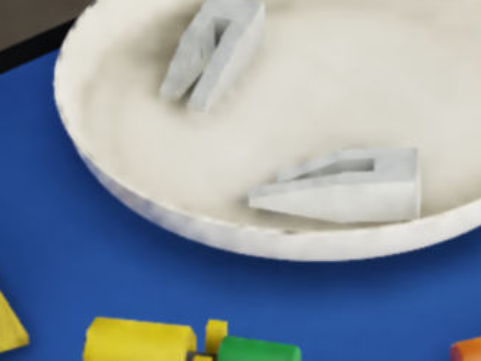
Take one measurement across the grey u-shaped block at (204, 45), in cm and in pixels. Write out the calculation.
Real span ≈ 2.8 cm
Edges: (183, 31), (244, 70)
Span in the image = √((244 - 183)² + (70 - 31)²) = 72 px
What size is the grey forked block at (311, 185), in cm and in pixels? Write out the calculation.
Real span ≈ 6.1 cm
Edges: (253, 187), (420, 184)
Span in the image = √((420 - 253)² + (187 - 184)²) = 167 px
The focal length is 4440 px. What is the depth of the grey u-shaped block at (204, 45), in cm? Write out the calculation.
Distance = focal length × real span / span in the image = 4440 × 2.8 / 72 = 172.7 cm
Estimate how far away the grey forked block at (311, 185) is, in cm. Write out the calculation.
Distance = focal length × real span / span in the image = 4440 × 6.1 / 167 = 162.2 cm
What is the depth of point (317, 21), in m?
1.708
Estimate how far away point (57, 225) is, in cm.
160.8
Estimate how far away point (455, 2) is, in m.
1.710
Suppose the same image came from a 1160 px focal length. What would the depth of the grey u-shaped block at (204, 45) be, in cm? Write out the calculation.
Distance = focal length × real span / span in the image = 1160 × 2.8 / 72 = 45.1 cm
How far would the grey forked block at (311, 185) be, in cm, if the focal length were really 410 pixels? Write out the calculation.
Distance = focal length × real span / span in the image = 410 × 6.1 / 167 = 15.0 cm
